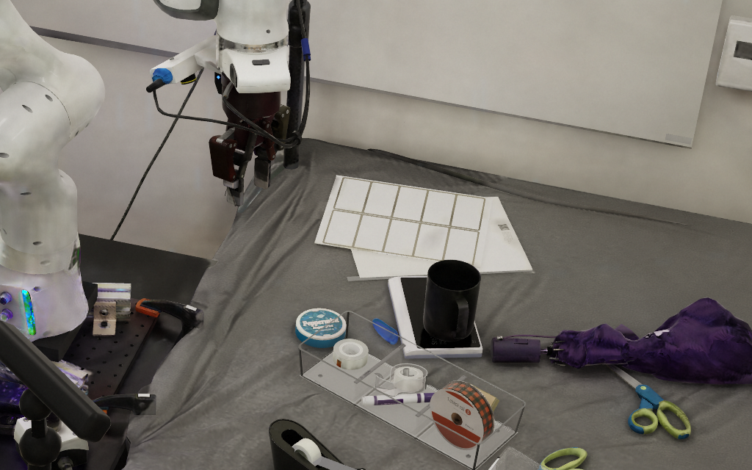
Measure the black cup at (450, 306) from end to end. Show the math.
Physical span ≈ 12.6 cm
Edge pixels: (447, 341), (455, 260)
Apparent span = sqrt((455 - 447)^2 + (341 - 260)^2) = 81 px
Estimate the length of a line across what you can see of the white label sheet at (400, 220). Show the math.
Physical span ≈ 27.8 cm
Edge pixels: (325, 209), (486, 233)
Apparent span = sqrt((486 - 325)^2 + (233 - 209)^2) = 163 px
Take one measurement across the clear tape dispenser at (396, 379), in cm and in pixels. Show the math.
Physical span ≈ 7.8 cm
Edge pixels: (375, 383), (427, 375)
Apparent span = sqrt((427 - 375)^2 + (383 - 375)^2) = 53 px
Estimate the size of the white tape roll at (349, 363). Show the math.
Physical span ≈ 5.3 cm
Edge pixels: (333, 352), (367, 356)
Apparent span = sqrt((367 - 333)^2 + (356 - 352)^2) = 34 px
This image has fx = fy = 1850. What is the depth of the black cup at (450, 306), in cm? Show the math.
Depth = focal length * physical span / apparent span = 1850 * 12.6 / 81 = 287.8 cm
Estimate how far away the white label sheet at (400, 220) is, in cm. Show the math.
Depth = focal length * physical span / apparent span = 1850 * 27.8 / 163 = 315.5 cm
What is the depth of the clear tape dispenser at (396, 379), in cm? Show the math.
Depth = focal length * physical span / apparent span = 1850 * 7.8 / 53 = 272.3 cm
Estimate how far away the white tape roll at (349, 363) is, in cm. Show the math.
Depth = focal length * physical span / apparent span = 1850 * 5.3 / 34 = 288.4 cm
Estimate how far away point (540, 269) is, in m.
3.08
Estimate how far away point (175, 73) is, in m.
2.25
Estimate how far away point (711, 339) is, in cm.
283.7
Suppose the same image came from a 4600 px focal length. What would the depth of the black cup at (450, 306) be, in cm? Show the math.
Depth = focal length * physical span / apparent span = 4600 * 12.6 / 81 = 715.6 cm
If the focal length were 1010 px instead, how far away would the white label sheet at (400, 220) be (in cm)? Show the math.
Depth = focal length * physical span / apparent span = 1010 * 27.8 / 163 = 172.3 cm
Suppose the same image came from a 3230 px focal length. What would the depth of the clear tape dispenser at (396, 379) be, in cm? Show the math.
Depth = focal length * physical span / apparent span = 3230 * 7.8 / 53 = 475.4 cm
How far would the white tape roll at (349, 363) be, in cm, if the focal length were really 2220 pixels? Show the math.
Depth = focal length * physical span / apparent span = 2220 * 5.3 / 34 = 346.1 cm
